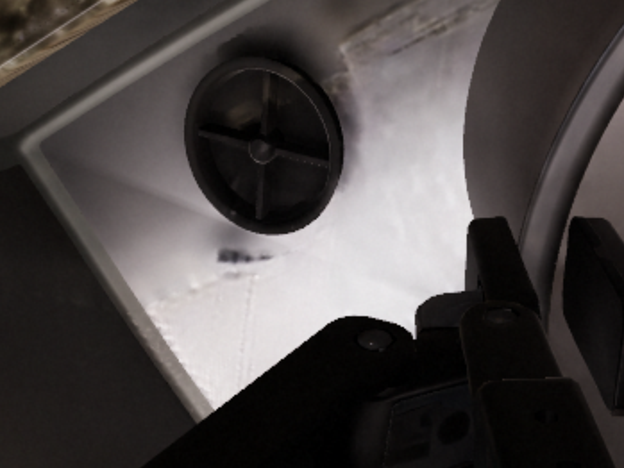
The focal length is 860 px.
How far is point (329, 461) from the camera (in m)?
0.129
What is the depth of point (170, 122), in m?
0.457
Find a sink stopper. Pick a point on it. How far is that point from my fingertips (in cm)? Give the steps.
Where the fingertips would meet: pixel (534, 263), depth ≈ 17.1 cm
Sink stopper: pixel (256, 117), depth ≈ 43.6 cm
Ahead = object depth - fingertip depth = 43.6 - 17.1 = 26.5 cm
Right of the fingertips ≈ -10.9 cm
Down from the fingertips ≈ -6.2 cm
Straight-line distance = sqrt(ahead^2 + right^2 + down^2) = sqrt(26.5^2 + (-10.9)^2 + (-6.2)^2) = 29.3 cm
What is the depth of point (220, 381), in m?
0.518
